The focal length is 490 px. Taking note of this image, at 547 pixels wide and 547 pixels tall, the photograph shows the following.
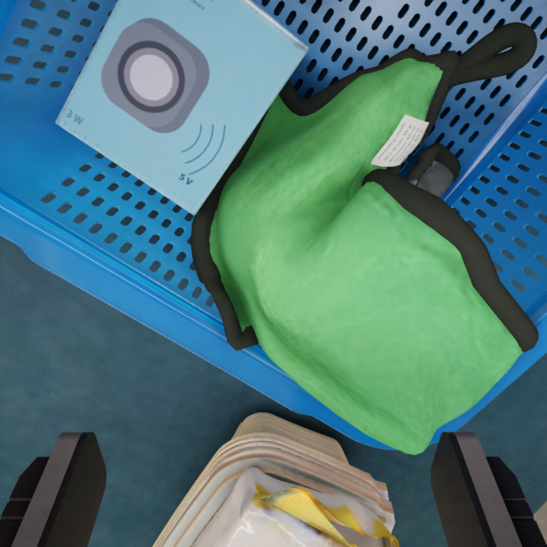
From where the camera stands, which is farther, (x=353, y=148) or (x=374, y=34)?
(x=374, y=34)

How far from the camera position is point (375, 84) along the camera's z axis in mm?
206

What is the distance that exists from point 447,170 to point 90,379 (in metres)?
0.281

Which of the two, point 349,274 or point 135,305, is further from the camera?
point 135,305

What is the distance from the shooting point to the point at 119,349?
346 millimetres

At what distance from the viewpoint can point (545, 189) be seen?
0.239m

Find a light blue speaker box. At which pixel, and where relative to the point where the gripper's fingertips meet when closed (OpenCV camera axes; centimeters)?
(190, 84), offset (-3.3, -12.0, 7.1)

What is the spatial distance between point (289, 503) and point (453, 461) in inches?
6.76

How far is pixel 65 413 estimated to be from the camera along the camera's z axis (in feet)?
1.215

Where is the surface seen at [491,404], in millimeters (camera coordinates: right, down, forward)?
(163, 98, 364)

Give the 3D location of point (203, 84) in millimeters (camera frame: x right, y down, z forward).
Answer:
(-29, -78, 200)

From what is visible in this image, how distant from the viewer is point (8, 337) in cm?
34.3

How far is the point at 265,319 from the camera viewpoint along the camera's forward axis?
211 mm

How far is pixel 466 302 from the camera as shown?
0.196 metres

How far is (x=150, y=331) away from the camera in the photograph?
0.340 m

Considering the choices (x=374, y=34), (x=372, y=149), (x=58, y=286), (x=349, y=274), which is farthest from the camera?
(x=58, y=286)

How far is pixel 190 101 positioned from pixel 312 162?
5.7 cm

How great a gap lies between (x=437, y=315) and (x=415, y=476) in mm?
249
